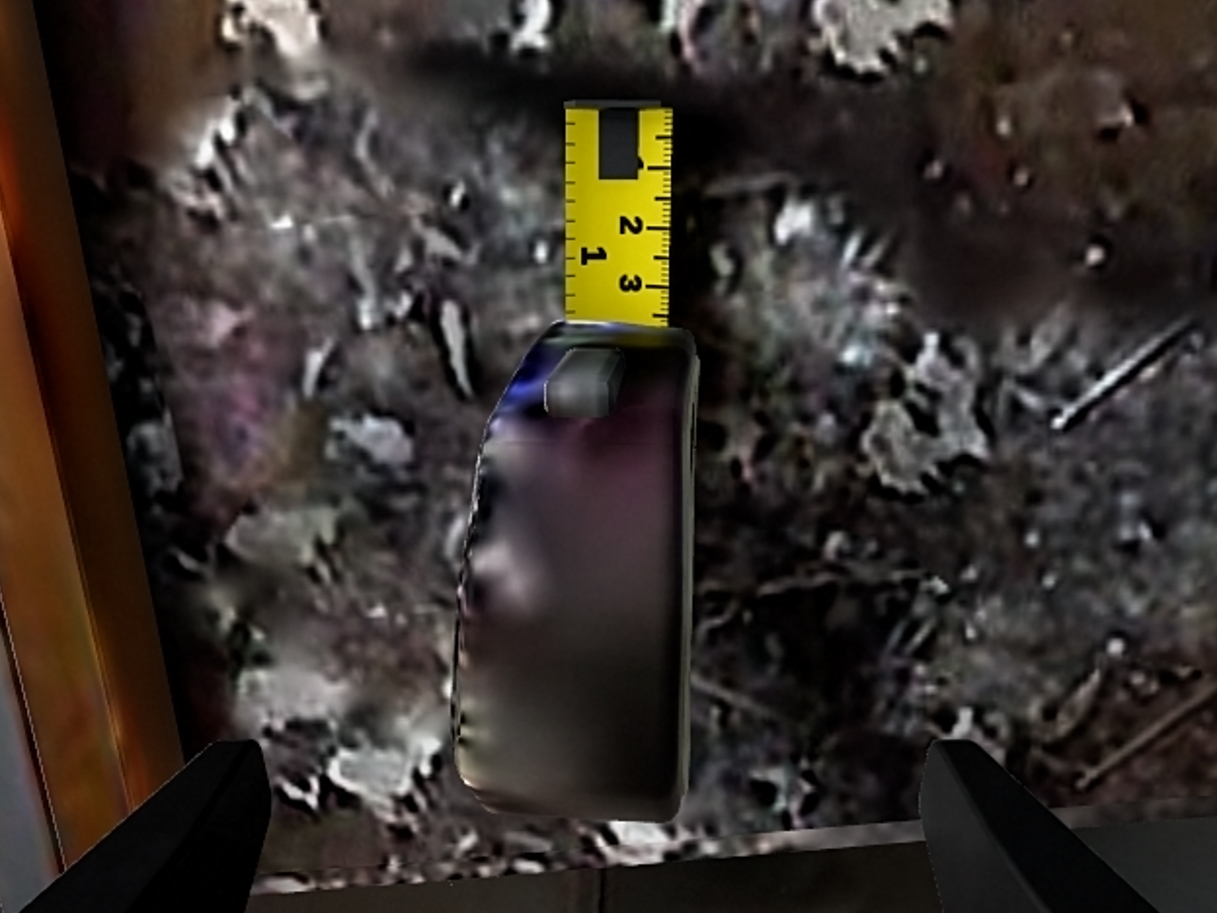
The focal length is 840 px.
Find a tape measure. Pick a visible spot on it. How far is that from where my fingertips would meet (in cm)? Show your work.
Where the fingertips would meet: at (594, 779), depth ≈ 8.7 cm
Tape measure: at (529, 656), depth ≈ 10.7 cm
Forward = object depth - fingertip depth = 10.7 - 8.7 = 2.0 cm
Right of the fingertips ≈ -0.9 cm
Down from the fingertips ≈ -0.5 cm
Total distance = √(forward² + right² + down²) = √(2.0² + (-0.9)² + (-0.5)²) = 2.2 cm
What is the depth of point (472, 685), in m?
0.11
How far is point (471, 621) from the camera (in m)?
0.11
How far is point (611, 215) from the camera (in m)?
0.15
